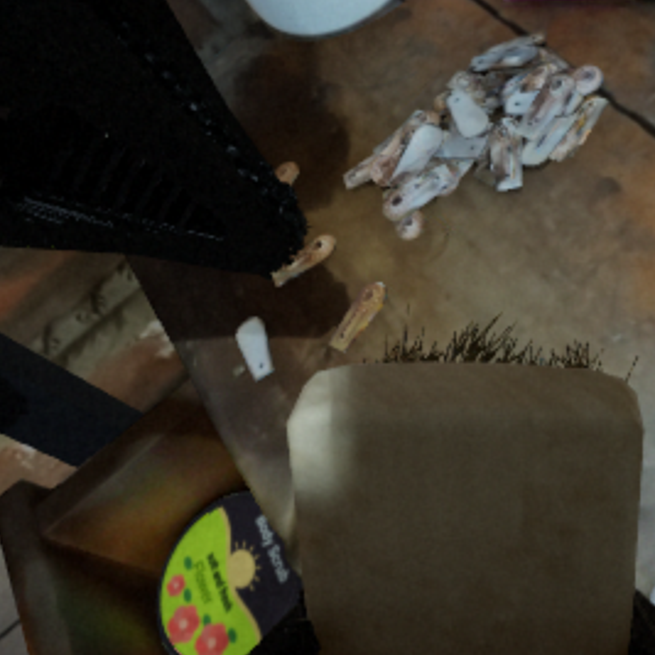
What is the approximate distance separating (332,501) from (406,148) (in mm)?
263

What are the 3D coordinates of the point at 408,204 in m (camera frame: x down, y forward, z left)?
(-0.043, 0.312, -0.031)

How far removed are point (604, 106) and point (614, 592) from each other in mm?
250

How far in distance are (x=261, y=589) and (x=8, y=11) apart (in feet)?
0.949

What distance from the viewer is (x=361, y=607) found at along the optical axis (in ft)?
0.260

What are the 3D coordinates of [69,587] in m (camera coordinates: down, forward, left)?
(0.119, 0.406, 0.113)

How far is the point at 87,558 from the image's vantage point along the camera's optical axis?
43.5cm

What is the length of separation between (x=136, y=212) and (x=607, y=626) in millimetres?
167

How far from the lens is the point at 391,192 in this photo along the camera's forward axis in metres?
0.324

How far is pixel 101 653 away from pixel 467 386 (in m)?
0.363

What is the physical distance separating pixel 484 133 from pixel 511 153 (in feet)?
0.071

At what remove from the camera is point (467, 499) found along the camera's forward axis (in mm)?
72

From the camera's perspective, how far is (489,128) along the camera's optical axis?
0.313m

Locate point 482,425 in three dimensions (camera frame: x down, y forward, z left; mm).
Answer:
(8, 68, -13)

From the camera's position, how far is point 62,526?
1.373ft

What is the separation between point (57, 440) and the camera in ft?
2.025

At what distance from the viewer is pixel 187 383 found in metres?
0.417

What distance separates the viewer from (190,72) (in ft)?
0.681
